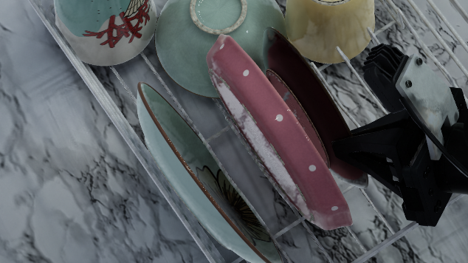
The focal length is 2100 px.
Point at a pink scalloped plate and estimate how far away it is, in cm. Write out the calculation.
Location: (327, 210)
Opposite edges: (214, 43), (336, 228)
Size in pixels = √((336 - 214)² + (228 - 43)²) = 222 px
True size ≈ 18.7 cm
Depth = focal length · true size / size in pixels = 2100 · 18.7 / 222 = 176.9 cm
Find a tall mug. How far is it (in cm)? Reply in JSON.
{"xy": [112, 7], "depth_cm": 182.0}
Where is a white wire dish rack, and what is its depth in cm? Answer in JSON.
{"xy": [102, 96], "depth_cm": 187.4}
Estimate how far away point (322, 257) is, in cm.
186.9
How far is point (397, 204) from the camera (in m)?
1.884
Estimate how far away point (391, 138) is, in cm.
169.3
